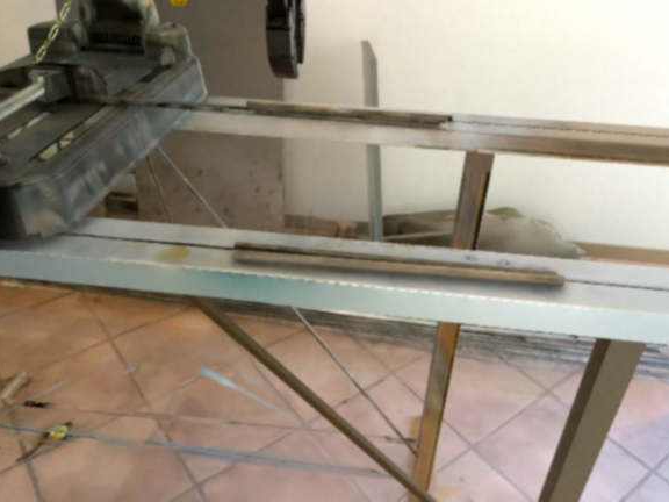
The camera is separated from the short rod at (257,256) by 48.5 cm.
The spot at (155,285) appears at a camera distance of 50.0 cm.
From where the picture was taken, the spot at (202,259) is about 49.2 cm away.
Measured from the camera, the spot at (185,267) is 48.4 cm away.
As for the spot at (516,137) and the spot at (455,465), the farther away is the spot at (455,465).
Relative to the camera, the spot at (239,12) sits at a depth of 165.3 cm.
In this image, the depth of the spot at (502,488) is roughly 135.4 cm.
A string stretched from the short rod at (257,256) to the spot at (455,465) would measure 111.7 cm.
